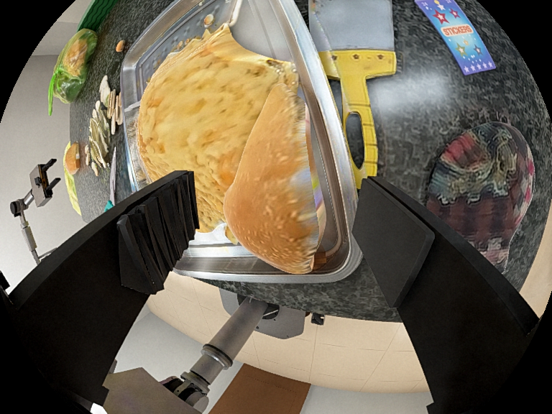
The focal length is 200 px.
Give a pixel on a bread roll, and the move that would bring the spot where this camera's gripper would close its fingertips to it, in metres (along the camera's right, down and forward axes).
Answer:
[277,149], offset (0.001, -0.033, 0.034)

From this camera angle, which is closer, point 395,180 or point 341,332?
point 395,180

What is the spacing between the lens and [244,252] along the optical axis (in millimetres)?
223

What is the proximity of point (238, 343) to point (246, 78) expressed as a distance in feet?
2.88

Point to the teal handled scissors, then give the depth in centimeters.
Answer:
[113,164], 30.6 centimeters

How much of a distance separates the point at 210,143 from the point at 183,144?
26 mm

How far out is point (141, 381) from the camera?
13.93 inches

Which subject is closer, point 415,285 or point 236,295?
point 415,285

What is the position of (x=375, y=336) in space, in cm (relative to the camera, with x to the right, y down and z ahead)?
(72.6, 94.0, 110.8)

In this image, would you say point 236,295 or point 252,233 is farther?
point 236,295

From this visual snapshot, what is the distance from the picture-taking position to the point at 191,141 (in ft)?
0.50

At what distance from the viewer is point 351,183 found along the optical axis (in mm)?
138

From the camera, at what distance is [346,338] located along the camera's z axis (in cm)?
121.1

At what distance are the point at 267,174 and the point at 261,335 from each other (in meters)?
1.87

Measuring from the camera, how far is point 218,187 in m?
0.17

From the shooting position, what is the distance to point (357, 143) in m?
0.15

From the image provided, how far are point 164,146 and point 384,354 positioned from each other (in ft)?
6.11

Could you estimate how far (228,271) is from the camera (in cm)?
21.9

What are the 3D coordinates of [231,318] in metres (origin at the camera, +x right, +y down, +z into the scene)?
(-0.201, 0.509, 0.792)
